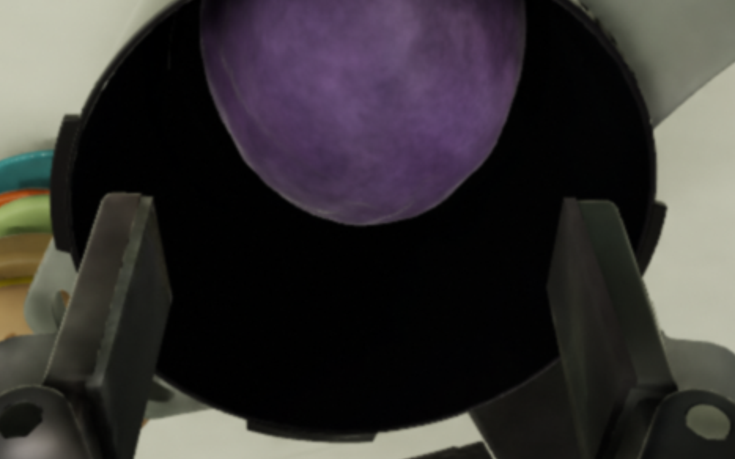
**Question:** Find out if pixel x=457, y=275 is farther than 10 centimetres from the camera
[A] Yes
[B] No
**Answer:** [A]

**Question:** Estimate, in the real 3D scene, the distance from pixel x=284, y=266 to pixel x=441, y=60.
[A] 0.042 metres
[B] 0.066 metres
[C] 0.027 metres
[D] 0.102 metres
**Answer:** [D]

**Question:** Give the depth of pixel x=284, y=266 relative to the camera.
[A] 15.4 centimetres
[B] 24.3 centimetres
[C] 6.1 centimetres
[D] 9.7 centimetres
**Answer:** [B]

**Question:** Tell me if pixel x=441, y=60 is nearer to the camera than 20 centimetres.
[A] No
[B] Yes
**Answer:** [B]

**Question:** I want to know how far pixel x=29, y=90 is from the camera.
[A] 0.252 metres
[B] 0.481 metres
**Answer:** [A]

